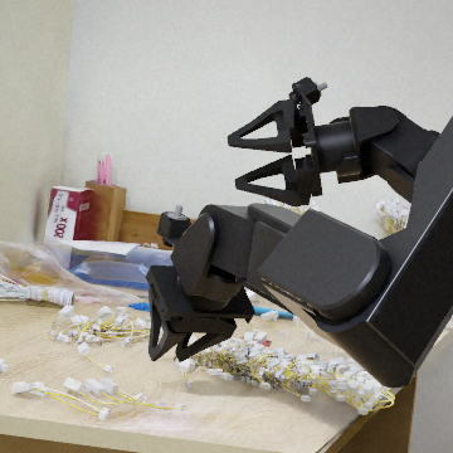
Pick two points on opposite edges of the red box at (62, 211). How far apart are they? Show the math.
Physical span ≈ 4.7 cm
Opposite edges: (47, 210), (80, 214)
Span in pixels = √((80 − 47)² + (214 − 210)²) = 33 px
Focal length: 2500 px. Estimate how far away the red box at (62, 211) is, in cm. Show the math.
Depth = focal length × physical span ÷ span in pixels = 2500 × 4.7 ÷ 33 = 356.1 cm
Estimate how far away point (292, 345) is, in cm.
299.7
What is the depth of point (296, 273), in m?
2.24
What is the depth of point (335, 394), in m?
2.65
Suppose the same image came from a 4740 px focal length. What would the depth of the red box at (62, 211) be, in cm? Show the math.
Depth = focal length × physical span ÷ span in pixels = 4740 × 4.7 ÷ 33 = 675.1 cm
